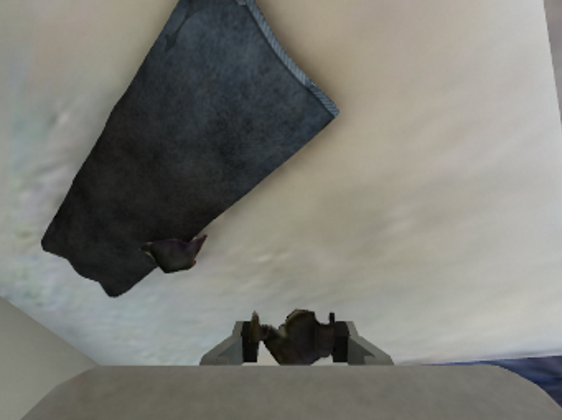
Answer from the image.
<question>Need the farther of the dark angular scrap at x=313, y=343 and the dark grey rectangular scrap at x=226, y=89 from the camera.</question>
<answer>The dark angular scrap.</answer>
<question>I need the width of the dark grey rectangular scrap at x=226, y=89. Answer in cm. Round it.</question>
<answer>8 centimeters.</answer>
